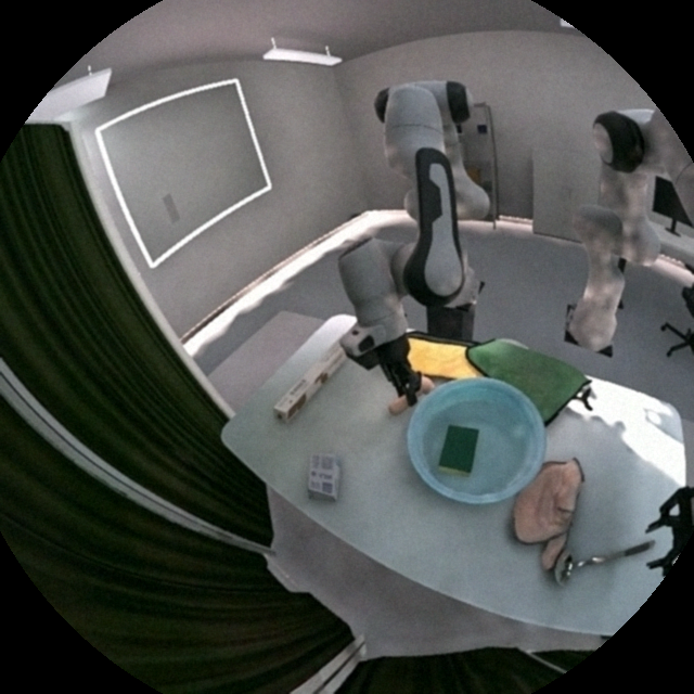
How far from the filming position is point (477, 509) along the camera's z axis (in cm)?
39.3

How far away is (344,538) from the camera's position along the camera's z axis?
41.3 centimetres

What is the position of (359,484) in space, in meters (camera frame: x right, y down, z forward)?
(0.025, 0.275, 0.494)

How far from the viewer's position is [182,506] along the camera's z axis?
58.7cm

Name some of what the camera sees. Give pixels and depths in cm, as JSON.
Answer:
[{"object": "green cloth", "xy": [556, 388], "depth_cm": 50.3}, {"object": "pink cloth", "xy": [553, 489], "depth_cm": 34.9}, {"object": "silver ladle", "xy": [566, 557], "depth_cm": 25.1}, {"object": "long white box", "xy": [301, 392], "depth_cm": 65.6}]

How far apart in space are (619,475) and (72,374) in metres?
1.162

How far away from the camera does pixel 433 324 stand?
3.109ft

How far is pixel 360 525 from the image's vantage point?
1.403 feet

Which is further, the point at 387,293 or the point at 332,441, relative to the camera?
the point at 332,441

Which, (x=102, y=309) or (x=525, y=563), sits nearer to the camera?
(x=525, y=563)

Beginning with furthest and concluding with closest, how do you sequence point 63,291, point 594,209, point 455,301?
point 455,301, point 594,209, point 63,291

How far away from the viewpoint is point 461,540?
0.359 meters

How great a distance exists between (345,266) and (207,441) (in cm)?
82.4

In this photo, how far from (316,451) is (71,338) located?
0.622m

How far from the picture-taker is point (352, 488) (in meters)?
0.490

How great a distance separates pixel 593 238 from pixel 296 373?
895 millimetres

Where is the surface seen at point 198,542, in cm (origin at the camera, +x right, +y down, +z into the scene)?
(-42.2, 55.8, 54.7)

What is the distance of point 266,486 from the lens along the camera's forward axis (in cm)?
122.8
